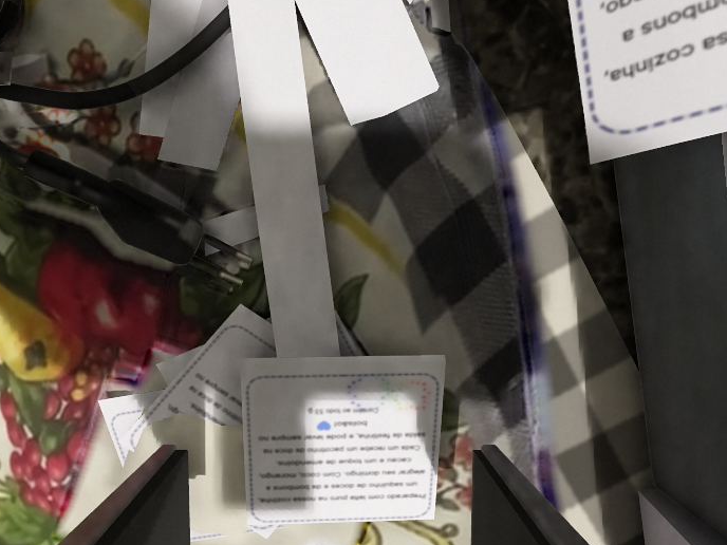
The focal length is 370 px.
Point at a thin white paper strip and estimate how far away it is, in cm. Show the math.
Position in the image: (292, 254)
Endpoints: (250, 170), (314, 161)
Apparent size = sqrt((314 - 250)^2 + (170 - 161)^2) = 65 px
True size ≈ 1.8 cm
Depth = focal length * true size / apparent size = 370 * 1.8 / 65 = 10.2 cm
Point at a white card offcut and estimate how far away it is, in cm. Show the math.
Position in the image: (354, 52)
Endpoints: (319, 52), (407, 13)
Apparent size = sqrt((407 - 319)^2 + (52 - 13)^2) = 96 px
True size ≈ 2.8 cm
Depth = focal length * true size / apparent size = 370 * 2.8 / 96 = 10.8 cm
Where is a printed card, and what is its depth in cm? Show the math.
Position in the image: (367, 458)
Endpoints: (243, 441), (440, 438)
Apparent size = sqrt((440 - 243)^2 + (441 - 438)^2) = 197 px
True size ≈ 6.2 cm
Depth = focal length * true size / apparent size = 370 * 6.2 / 197 = 11.6 cm
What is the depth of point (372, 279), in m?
0.116
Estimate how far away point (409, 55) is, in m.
0.108
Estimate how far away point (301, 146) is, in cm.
10.7
